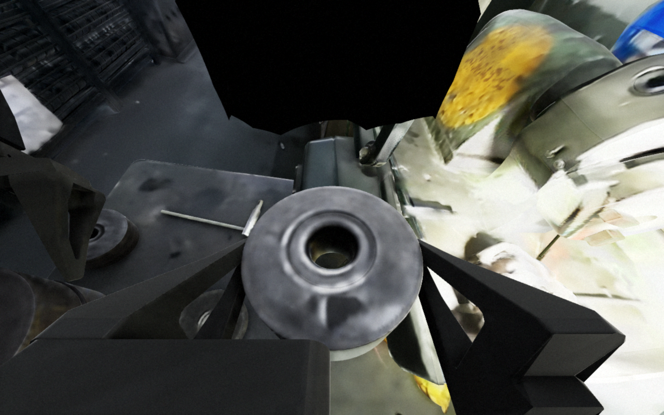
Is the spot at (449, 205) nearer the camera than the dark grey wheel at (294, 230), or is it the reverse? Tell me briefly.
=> The nearer one is the dark grey wheel at (294, 230).
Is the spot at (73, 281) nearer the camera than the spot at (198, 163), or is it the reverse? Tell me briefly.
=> The nearer one is the spot at (73, 281).
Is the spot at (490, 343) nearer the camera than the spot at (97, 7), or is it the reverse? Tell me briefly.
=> The nearer one is the spot at (490, 343).
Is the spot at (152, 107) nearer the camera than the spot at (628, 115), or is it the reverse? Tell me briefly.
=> The nearer one is the spot at (628, 115).
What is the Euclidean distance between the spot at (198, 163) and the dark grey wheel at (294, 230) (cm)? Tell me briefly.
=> Around 131.0 cm.
